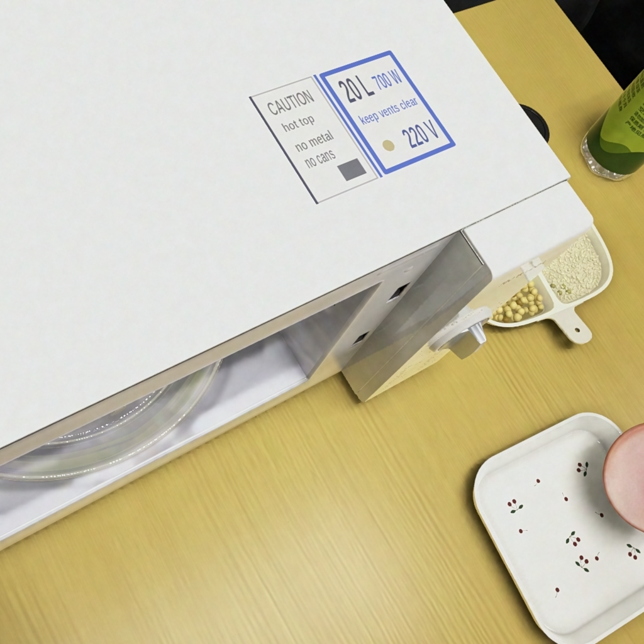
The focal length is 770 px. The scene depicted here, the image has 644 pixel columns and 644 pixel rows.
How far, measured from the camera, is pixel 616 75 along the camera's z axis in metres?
1.393

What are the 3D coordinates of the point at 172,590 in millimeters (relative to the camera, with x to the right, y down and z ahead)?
(-103, 185, 532)

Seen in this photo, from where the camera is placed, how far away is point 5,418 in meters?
0.305

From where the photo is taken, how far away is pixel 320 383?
617 mm

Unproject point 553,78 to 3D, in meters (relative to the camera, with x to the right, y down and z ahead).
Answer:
(0.243, -0.257, 0.813)

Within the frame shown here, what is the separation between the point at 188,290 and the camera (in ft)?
1.128

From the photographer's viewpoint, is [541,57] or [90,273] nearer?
[90,273]

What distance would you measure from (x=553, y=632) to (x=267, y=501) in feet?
0.772

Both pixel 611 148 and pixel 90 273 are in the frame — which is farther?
pixel 611 148

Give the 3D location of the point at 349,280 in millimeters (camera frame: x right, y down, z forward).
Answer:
(13, -20, 367)

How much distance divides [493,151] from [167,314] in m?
0.200

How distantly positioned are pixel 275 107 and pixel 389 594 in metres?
0.362

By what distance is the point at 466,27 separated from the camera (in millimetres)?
811

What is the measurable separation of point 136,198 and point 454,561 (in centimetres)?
38.2

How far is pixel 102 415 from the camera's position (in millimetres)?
344

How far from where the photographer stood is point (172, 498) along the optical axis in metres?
0.556

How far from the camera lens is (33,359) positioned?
31.6cm

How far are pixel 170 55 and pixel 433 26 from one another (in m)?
0.155

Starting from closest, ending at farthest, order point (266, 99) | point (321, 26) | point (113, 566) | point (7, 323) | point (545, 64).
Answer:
point (7, 323) < point (266, 99) < point (321, 26) < point (113, 566) < point (545, 64)

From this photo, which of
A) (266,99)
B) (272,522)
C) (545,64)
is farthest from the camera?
(545,64)

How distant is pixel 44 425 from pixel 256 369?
253 mm

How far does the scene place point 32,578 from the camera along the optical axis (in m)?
0.514

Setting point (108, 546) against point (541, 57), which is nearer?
point (108, 546)
